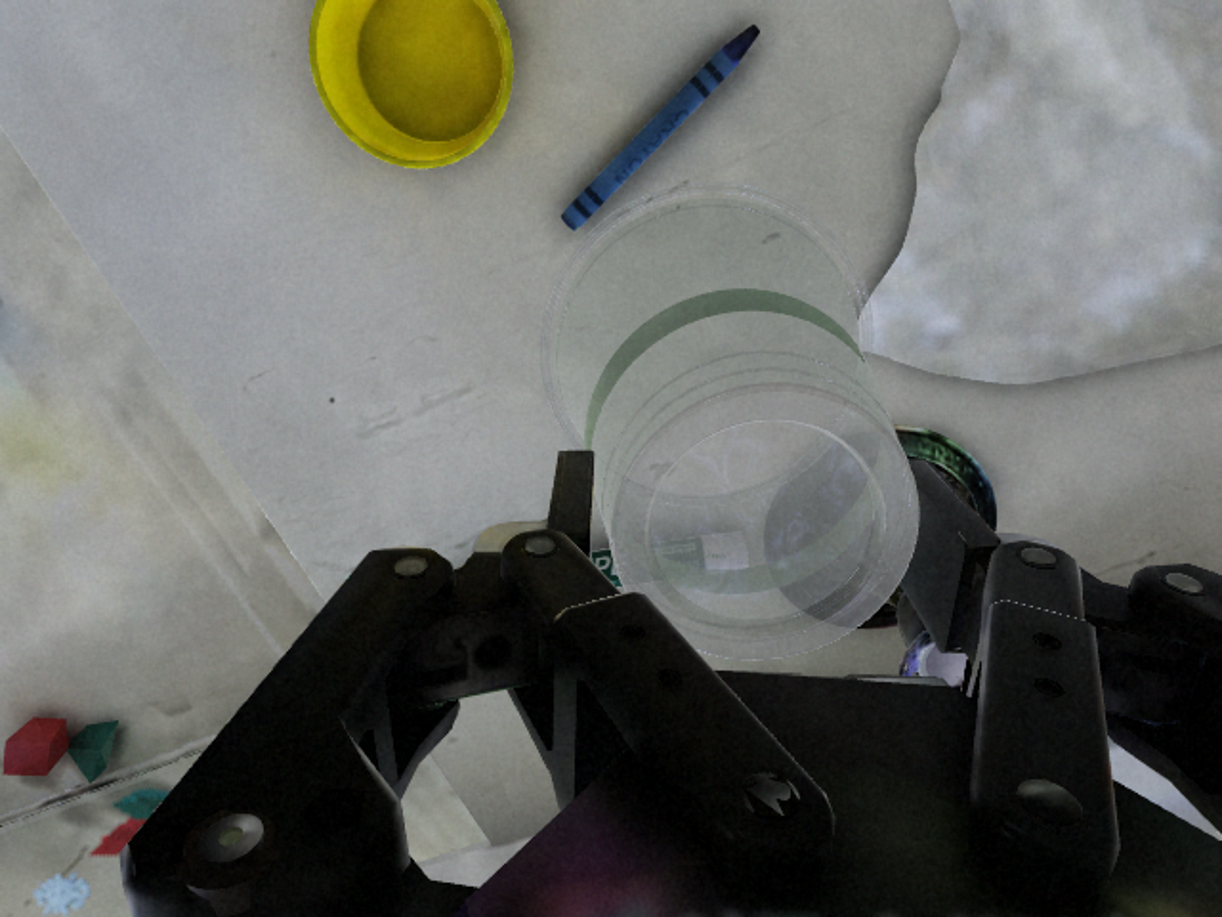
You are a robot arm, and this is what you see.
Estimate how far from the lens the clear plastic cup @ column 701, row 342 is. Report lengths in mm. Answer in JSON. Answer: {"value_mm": 144}
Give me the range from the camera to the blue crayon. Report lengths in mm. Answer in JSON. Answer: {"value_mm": 269}
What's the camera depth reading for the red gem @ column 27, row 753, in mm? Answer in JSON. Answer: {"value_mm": 630}
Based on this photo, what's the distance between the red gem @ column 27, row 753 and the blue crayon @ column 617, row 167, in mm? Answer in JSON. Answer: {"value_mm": 666}
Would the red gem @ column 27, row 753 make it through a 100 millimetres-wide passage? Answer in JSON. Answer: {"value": true}
